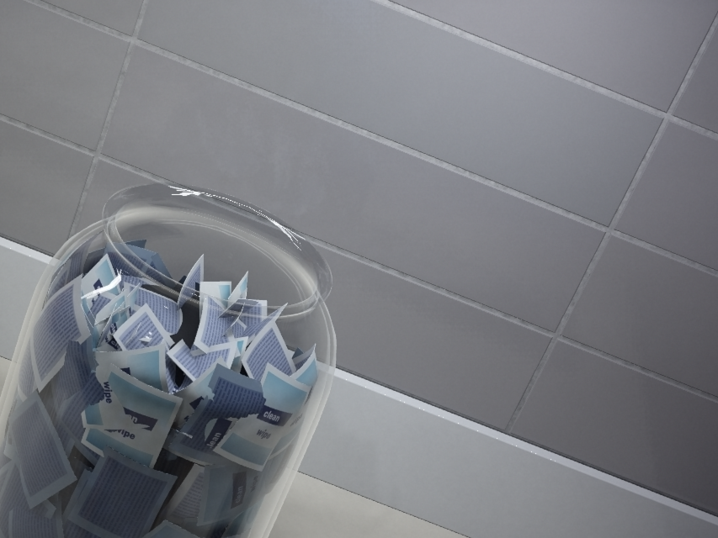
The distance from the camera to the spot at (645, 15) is 1031 mm.
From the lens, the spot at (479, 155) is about 1089 mm away.
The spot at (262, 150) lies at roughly 1107 mm from the camera.
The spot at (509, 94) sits 1067 mm from the camera.
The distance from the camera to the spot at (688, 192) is 1083 mm.
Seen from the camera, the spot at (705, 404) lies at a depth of 1157 mm.
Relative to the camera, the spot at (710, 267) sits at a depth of 1107 mm.
